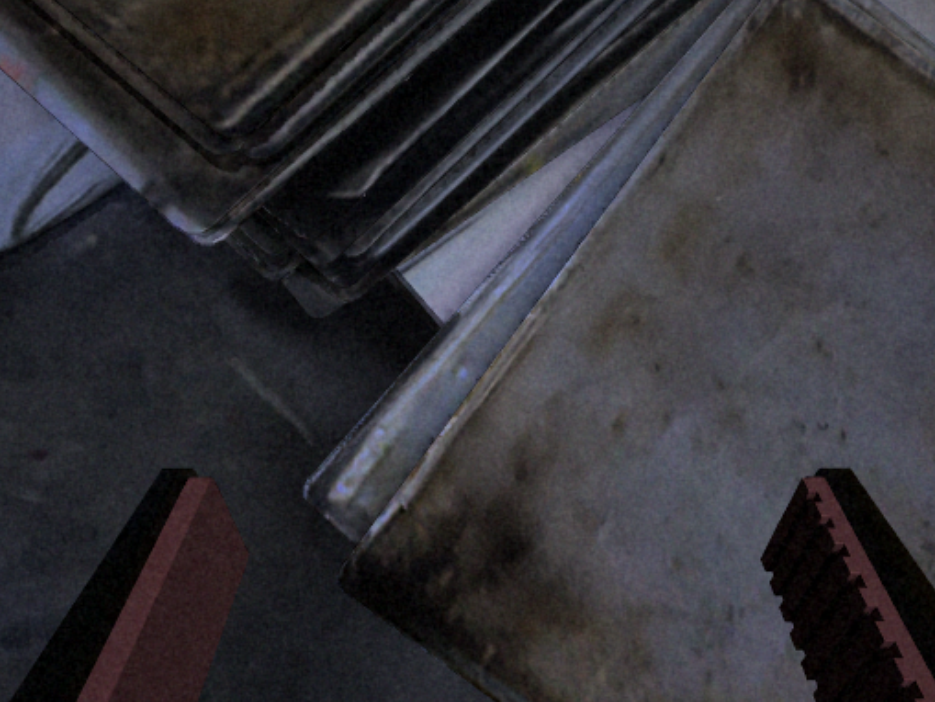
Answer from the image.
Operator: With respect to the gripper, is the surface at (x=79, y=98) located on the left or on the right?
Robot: left
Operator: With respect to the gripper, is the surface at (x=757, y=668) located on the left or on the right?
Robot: right
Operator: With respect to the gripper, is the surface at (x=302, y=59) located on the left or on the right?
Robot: left
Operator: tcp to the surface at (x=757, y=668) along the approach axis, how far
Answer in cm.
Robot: 6.2
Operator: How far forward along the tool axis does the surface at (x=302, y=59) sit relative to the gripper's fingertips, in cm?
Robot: 15.4
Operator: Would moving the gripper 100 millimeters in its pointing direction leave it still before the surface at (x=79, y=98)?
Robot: Yep
